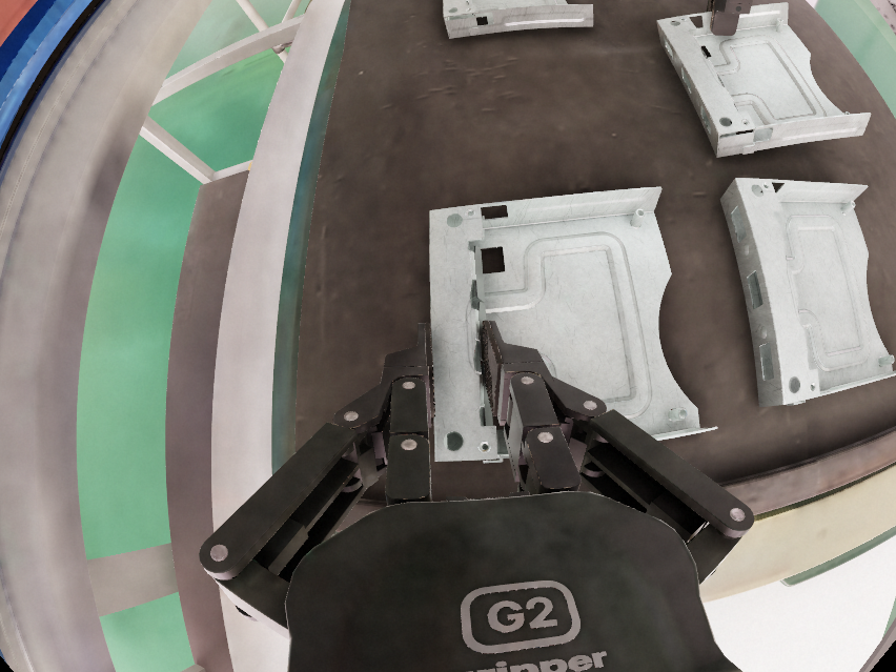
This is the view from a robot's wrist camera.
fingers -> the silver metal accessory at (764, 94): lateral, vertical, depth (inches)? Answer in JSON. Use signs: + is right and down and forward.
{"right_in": 8.0, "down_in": -5.5, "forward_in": 1.9}
